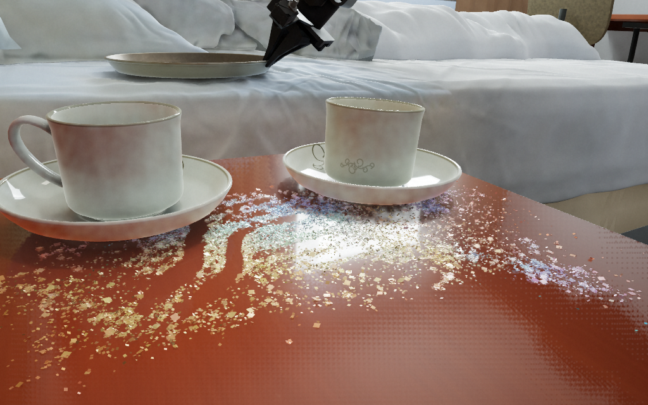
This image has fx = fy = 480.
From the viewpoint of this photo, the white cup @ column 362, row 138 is 324mm away.
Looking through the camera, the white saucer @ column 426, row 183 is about 368mm away.
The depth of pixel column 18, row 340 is 186mm.
